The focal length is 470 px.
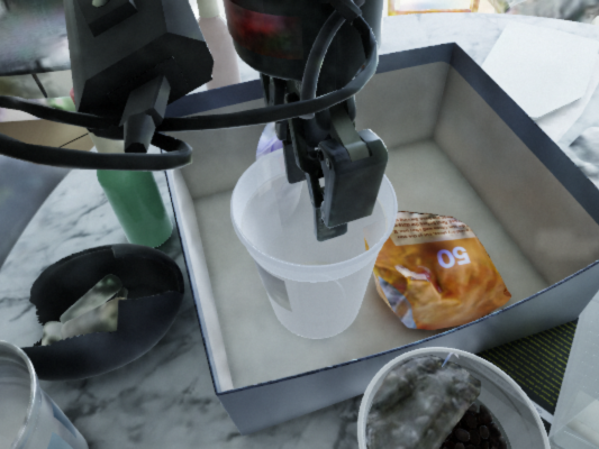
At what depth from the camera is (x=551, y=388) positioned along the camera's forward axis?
37.3cm

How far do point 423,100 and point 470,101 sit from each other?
5.9cm

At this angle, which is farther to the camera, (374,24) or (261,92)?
(261,92)

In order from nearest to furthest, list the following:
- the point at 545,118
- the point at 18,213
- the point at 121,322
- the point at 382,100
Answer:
the point at 121,322
the point at 382,100
the point at 18,213
the point at 545,118

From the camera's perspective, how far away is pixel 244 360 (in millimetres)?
400

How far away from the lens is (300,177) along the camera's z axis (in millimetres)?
346

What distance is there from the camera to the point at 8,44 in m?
1.335

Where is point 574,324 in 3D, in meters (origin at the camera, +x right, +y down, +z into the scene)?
(0.240, 0.088, 0.407)

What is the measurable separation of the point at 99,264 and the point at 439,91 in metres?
0.396

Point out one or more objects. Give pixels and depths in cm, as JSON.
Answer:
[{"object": "orange bag", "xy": [457, 277], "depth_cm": 37.1}, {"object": "black container", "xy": [96, 318], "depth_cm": 37.4}]

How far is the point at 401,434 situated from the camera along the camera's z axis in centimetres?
24.4

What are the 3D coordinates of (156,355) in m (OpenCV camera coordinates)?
(-0.124, 0.114, 0.411)

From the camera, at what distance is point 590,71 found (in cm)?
63.9

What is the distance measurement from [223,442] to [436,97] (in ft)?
1.346

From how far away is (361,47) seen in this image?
0.209 metres

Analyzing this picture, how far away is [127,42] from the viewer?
134mm

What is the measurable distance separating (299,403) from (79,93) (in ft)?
0.860

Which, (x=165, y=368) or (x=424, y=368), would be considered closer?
(x=424, y=368)
